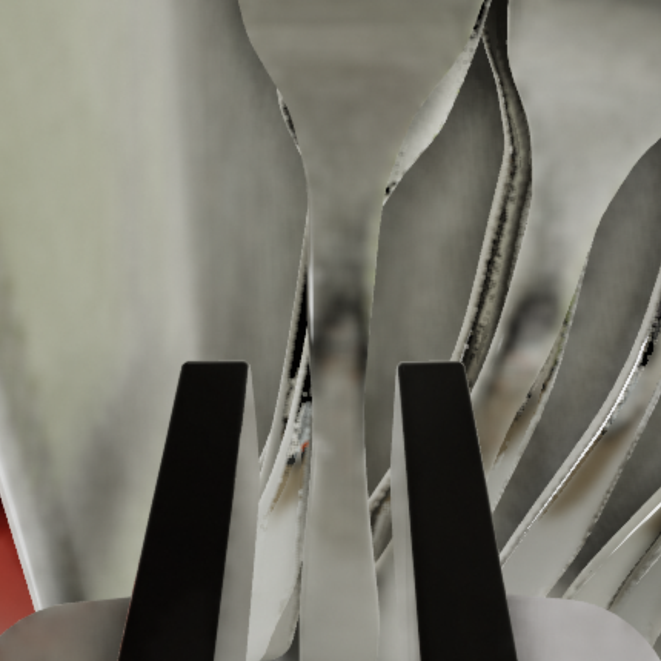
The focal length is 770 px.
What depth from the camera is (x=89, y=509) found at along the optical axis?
0.08 m

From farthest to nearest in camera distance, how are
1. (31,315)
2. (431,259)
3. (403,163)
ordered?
(431,259) > (403,163) > (31,315)

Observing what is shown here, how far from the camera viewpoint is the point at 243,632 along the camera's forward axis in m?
0.08

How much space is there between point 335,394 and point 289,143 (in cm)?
3.5

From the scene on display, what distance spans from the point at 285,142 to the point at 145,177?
0.02 metres

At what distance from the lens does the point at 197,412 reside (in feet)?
0.25

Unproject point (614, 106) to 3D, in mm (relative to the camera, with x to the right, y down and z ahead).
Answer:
(28, -22, 74)

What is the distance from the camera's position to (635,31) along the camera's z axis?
7.1 centimetres

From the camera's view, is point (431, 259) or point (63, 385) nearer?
point (63, 385)

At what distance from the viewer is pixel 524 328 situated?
81 mm

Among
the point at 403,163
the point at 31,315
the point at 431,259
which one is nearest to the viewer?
the point at 31,315

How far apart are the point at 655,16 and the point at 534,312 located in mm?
31

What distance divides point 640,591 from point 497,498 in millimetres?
44

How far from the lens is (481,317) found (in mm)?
98

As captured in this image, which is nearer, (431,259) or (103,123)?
(103,123)

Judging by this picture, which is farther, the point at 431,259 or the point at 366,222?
the point at 431,259

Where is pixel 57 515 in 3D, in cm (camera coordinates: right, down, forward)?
(-2.5, 1.7, 7.3)

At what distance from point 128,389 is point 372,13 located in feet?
0.16

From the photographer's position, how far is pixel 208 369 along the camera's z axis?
81 millimetres

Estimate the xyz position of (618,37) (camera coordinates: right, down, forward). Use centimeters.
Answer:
(2.8, -2.8, 7.2)

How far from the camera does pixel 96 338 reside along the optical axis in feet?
0.24

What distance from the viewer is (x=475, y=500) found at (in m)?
0.07
